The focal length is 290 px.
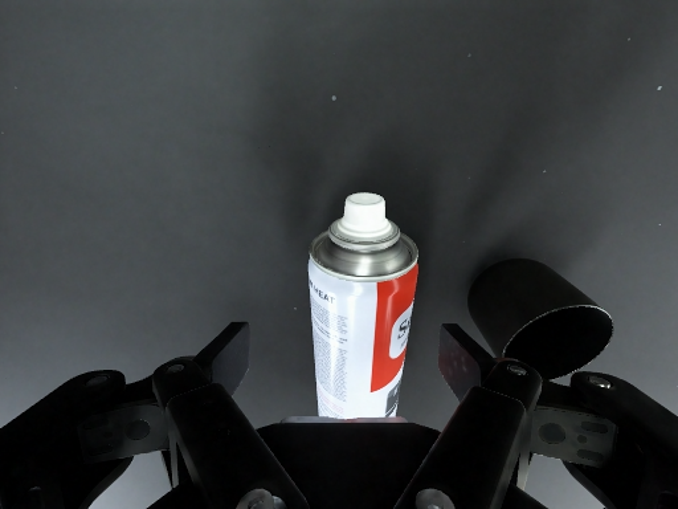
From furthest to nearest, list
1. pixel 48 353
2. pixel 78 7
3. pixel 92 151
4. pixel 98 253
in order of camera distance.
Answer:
pixel 48 353
pixel 98 253
pixel 92 151
pixel 78 7

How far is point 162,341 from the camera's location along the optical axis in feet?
0.636

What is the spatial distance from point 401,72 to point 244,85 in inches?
2.64

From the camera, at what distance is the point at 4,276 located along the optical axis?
0.530 ft

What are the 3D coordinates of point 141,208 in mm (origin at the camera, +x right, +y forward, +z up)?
(-99, 148, 23)

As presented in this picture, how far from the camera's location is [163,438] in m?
0.082

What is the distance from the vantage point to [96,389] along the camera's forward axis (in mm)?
76

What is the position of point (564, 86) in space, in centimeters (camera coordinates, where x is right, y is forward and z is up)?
(10.2, 13.3, 7.6)

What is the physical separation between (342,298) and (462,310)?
0.114m

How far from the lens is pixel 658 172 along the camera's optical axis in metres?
0.158

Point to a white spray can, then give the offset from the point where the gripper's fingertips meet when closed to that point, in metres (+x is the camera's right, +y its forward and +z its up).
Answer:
(352, 297), offset (0.004, -0.024, 0.020)

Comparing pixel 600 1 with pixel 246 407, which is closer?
pixel 600 1

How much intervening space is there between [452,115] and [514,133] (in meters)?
0.033

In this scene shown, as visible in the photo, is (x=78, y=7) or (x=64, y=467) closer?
(x=64, y=467)

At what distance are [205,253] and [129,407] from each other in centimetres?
9.6

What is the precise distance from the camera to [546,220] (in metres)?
0.168

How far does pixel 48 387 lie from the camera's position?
0.684ft

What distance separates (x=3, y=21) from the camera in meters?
0.109
